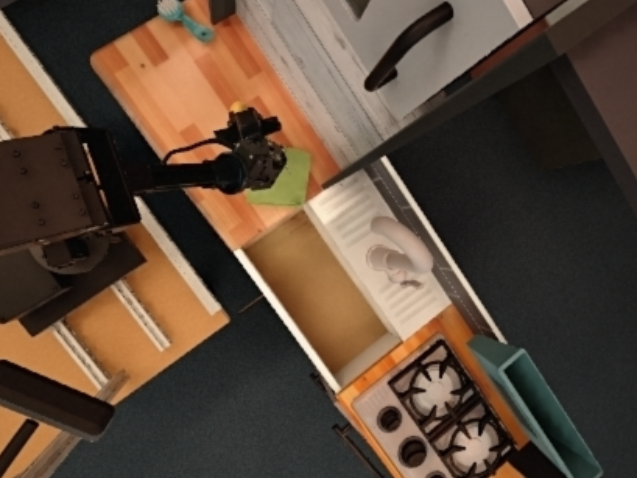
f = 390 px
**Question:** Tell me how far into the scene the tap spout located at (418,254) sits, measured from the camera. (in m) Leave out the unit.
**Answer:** 0.516

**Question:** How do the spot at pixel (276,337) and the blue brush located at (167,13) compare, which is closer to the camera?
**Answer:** blue brush located at (167,13)

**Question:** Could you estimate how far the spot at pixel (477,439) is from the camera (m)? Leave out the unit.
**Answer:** 0.768

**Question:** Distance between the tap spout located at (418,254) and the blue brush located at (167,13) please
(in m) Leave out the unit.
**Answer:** 0.578

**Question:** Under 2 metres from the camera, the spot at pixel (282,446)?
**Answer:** Yes

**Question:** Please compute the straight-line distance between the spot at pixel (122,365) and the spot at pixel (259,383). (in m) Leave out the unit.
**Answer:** 0.662

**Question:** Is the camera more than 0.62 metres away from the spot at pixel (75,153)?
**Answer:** No

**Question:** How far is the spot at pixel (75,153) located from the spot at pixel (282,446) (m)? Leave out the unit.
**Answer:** 1.241

